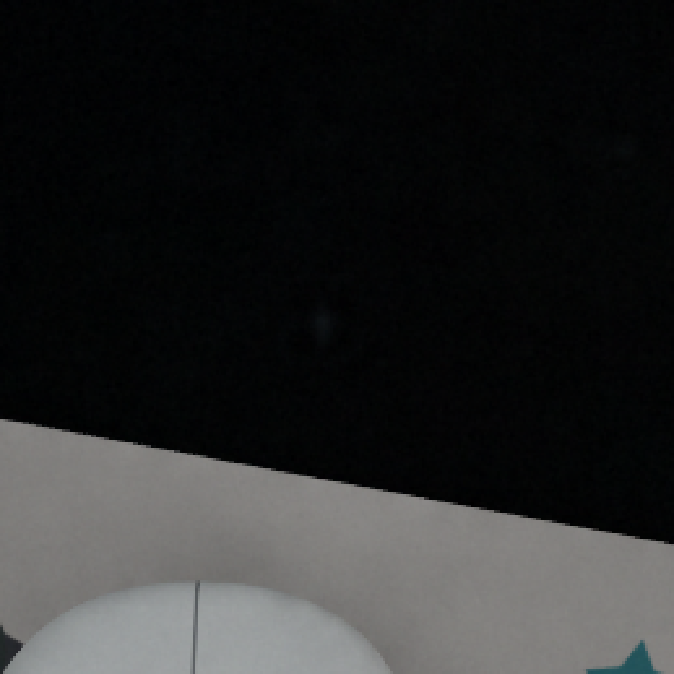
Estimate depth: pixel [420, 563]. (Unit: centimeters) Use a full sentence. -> Pixel [420, 563] has a depth from the camera of 14.7 cm.
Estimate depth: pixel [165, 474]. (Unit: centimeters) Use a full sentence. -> Pixel [165, 474] has a depth from the camera of 14.2 cm.
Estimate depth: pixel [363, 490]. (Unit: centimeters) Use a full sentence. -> Pixel [363, 490] has a depth from the camera of 14.7 cm.
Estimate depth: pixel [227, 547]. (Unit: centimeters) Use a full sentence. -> Pixel [227, 547] has a depth from the camera of 14.1 cm.
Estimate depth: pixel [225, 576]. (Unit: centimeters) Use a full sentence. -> Pixel [225, 576] has a depth from the camera of 14.0 cm.
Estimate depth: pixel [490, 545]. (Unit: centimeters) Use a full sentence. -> Pixel [490, 545] has a depth from the camera of 15.0 cm.
